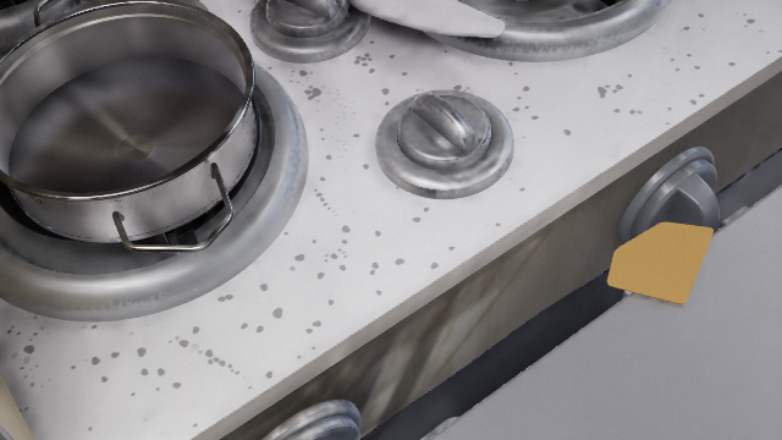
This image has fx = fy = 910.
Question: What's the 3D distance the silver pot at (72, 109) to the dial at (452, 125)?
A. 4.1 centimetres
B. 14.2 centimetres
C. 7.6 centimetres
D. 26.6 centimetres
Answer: B

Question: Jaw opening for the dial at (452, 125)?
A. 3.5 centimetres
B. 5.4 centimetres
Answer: A

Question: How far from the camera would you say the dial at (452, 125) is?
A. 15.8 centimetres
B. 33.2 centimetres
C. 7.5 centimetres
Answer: B

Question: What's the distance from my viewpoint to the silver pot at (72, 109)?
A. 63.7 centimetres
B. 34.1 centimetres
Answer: B

